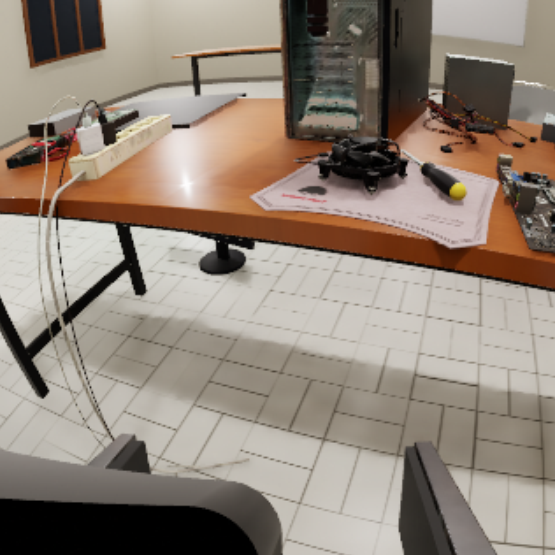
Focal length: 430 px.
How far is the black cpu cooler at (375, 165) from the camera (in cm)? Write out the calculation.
Actual size ≈ 10.0 cm
Edge pixels: (328, 159), (405, 170)
Apparent size = √((405 − 328)² + (170 − 159)²) = 78 px
Distance from the camera = focal length × actual size / apparent size = 430 × 10.0 / 78 = 55.1 cm
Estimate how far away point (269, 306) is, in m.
1.584
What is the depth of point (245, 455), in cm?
107.2
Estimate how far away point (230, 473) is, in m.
1.028
